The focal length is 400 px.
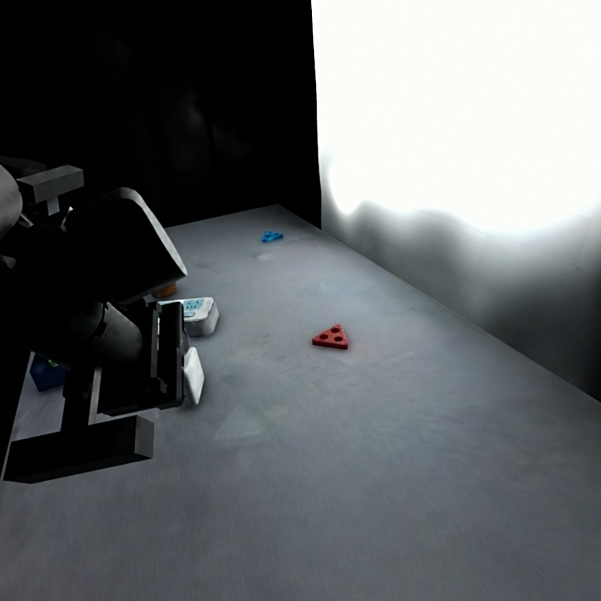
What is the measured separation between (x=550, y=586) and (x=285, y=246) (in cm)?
74.1

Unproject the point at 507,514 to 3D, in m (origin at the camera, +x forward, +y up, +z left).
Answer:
(0.328, -0.180, -0.174)

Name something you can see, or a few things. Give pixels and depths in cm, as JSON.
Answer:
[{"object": "red triangle block", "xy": [331, 338], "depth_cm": 56.2}]

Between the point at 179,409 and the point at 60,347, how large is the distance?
0.764ft

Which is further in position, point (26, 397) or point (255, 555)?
point (26, 397)

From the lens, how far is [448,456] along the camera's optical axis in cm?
38.3

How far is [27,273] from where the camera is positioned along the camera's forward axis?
9.87 inches

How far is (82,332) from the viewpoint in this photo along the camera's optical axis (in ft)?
0.916

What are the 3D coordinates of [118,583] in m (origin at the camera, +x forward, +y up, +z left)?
(0.321, -0.224, 0.144)

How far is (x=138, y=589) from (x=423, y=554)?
0.735 ft

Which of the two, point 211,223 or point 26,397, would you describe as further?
point 211,223

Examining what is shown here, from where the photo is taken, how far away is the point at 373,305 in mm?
642

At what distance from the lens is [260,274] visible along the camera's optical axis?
792 mm

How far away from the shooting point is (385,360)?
519 mm

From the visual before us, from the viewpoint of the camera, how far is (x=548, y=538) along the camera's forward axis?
1.009ft

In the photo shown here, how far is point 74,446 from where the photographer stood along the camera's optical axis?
10.81 inches

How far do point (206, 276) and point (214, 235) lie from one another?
0.806ft

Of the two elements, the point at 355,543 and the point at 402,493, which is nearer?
the point at 355,543
